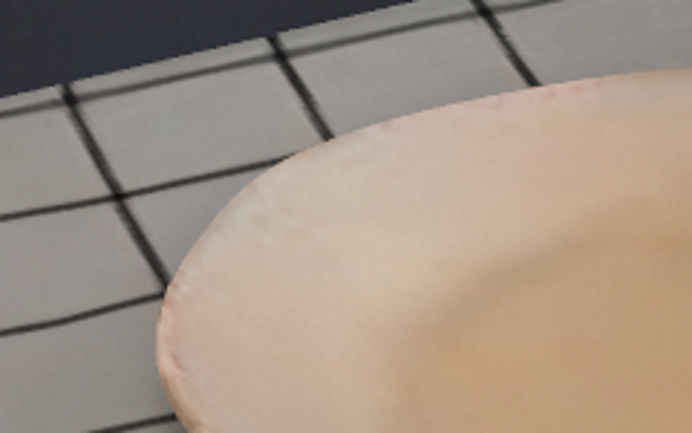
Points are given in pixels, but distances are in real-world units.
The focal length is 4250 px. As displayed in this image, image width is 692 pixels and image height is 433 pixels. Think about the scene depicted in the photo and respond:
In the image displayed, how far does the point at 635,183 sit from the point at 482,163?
32 millimetres

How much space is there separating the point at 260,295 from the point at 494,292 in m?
0.049

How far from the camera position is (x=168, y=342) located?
806 mm

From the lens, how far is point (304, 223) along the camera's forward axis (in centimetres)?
86.2

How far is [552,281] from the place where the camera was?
0.852 m

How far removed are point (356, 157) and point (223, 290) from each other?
6.4cm

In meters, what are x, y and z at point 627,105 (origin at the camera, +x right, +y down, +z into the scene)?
(0.059, -0.023, 0.898)

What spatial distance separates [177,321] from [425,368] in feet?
0.169

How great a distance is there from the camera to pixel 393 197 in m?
0.874

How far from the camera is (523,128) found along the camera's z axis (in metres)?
0.892

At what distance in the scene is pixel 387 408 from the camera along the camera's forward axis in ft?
2.689

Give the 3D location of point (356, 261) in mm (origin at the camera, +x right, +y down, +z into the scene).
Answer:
(2, 9, 855)

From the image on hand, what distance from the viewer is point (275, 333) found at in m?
0.827

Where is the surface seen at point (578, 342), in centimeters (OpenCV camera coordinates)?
(4.6, 2.5, 83.5)

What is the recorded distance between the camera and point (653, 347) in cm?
83.3

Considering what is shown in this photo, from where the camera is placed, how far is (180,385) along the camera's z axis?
793mm

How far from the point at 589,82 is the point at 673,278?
6.7 centimetres
